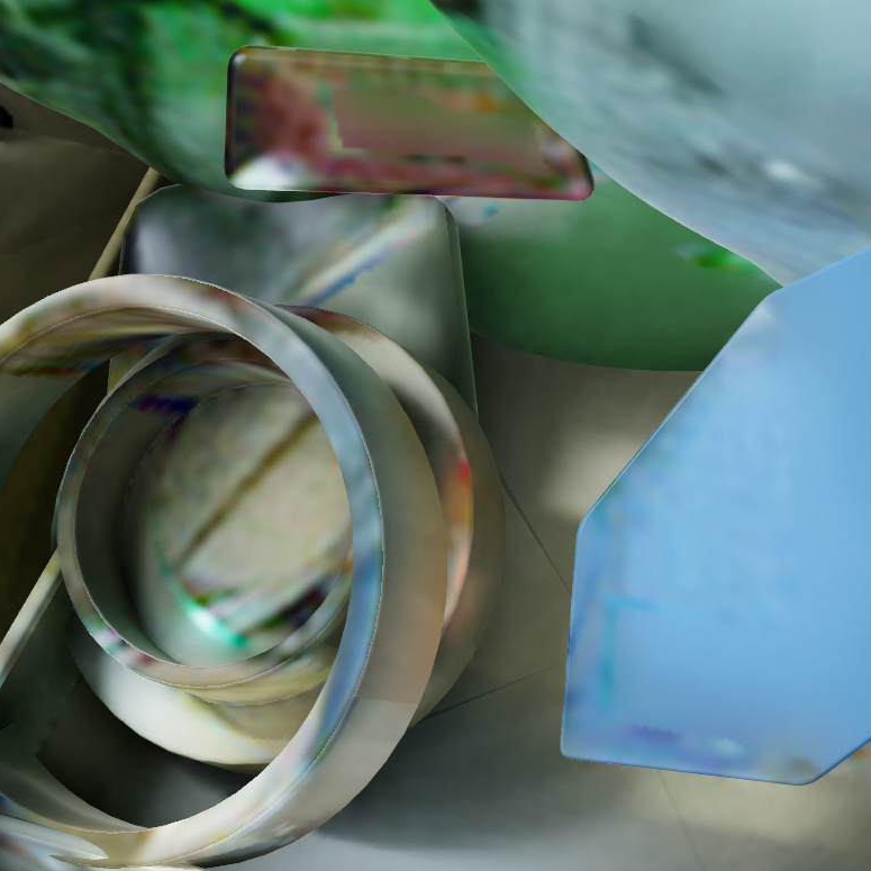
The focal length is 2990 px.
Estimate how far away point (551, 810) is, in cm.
43.0
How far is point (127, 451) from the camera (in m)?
0.429
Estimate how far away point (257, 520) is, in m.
0.422
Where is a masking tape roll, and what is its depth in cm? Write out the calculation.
Pixel: (78, 335)
Endpoints: (162, 274), (162, 864)
Apparent size = 864 − 274 = 590 px
Real size ≈ 7.8 cm
Distance from the camera = focal length × real size ÷ apparent size = 2990 × 7.8 ÷ 590 = 39.5 cm
